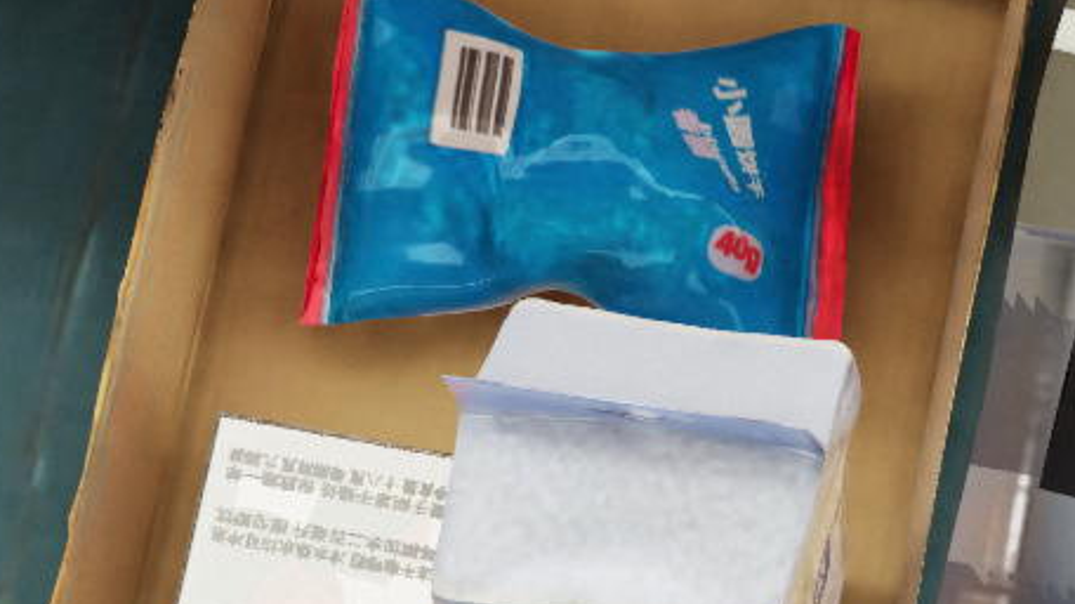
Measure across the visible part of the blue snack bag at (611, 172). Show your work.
Physical size ≈ 17.0 cm
Edge pixels: (328, 135), (848, 204)
Size in the image = √((848 − 328)² + (204 − 135)²) = 525 px
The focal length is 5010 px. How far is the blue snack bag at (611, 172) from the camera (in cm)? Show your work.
Distance from the camera = focal length × physical size / size in the image = 5010 × 17.0 / 525 = 162.2 cm
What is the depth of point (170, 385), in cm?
161.0
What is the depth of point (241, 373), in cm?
163.7
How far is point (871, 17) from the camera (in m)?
1.68
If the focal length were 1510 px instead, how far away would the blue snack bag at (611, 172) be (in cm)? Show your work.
Distance from the camera = focal length × physical size / size in the image = 1510 × 17.0 / 525 = 48.9 cm
